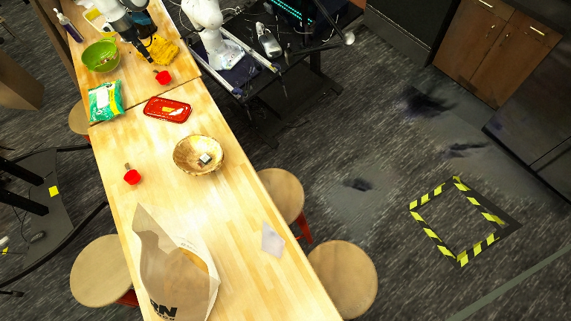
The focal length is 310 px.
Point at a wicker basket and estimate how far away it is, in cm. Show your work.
Location: (183, 157)
Opposite edges: (172, 154), (222, 154)
Apparent size = 222 - 172 = 50 px
True size ~ 21.4 cm
Distance from the camera = focal length * true size / apparent size = 310 * 21.4 / 50 = 132.7 cm
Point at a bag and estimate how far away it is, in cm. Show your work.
Location: (194, 287)
Opposite edges: (139, 274), (206, 247)
Apparent size = sqrt((206 - 139)**2 + (274 - 247)**2) = 72 px
True size ~ 21.0 cm
Distance from the camera = focal length * true size / apparent size = 310 * 21.0 / 72 = 90.4 cm
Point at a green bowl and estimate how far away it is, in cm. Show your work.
Location: (94, 54)
Opposite edges: (81, 61), (118, 51)
Apparent size = sqrt((118 - 81)**2 + (61 - 51)**2) = 38 px
True size ~ 19.9 cm
Distance from the camera = focal length * true size / apparent size = 310 * 19.9 / 38 = 162.3 cm
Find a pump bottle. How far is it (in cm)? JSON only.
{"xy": [75, 31], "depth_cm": 172.3}
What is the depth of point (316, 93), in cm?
257.2
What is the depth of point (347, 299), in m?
1.339
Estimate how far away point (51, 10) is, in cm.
176.1
